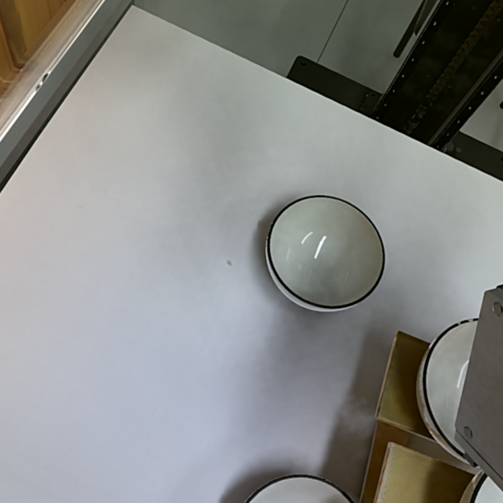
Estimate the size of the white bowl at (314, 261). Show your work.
True span: about 11.5 cm
Edge pixels: (266, 253), (385, 253)
Span in pixels = 385 - 266 = 119 px
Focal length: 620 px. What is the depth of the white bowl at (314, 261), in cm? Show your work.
Distance from the camera = focal length * true span / span in pixels = 620 * 11.5 / 119 = 59.9 cm
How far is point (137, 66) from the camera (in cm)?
67.6
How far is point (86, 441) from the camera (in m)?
0.526
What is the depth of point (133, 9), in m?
0.703
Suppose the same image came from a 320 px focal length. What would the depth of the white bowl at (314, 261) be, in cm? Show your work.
Distance from the camera = focal length * true span / span in pixels = 320 * 11.5 / 119 = 30.9 cm
